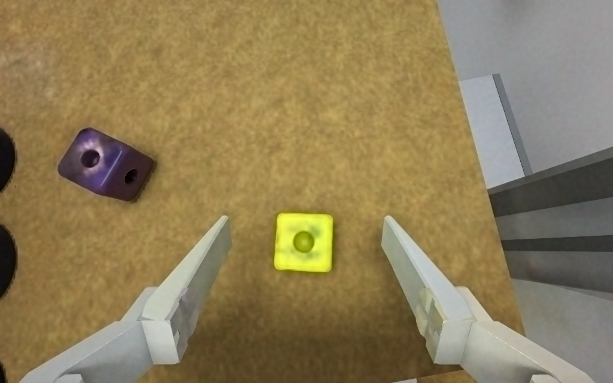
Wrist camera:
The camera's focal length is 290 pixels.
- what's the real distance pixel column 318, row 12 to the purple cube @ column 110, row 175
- Just about 19.7 cm.
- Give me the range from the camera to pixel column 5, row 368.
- Looks like 18.7 cm.
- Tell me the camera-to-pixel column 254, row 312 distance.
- Around 19.1 cm.
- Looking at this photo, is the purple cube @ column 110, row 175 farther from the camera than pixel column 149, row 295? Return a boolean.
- True
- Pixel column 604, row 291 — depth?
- 16.4 cm.
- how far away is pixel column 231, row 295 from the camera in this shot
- Maybe 19.3 cm.
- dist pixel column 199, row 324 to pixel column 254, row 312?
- About 3.8 cm, straight-line.
